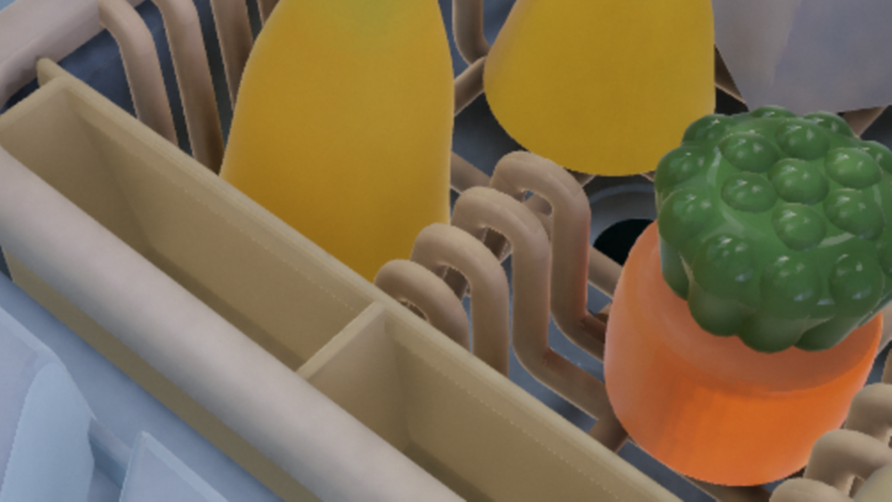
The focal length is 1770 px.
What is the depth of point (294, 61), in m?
0.233
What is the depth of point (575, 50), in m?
0.277
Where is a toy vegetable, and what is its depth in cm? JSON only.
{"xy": [688, 371], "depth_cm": 22.0}
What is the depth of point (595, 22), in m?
0.274
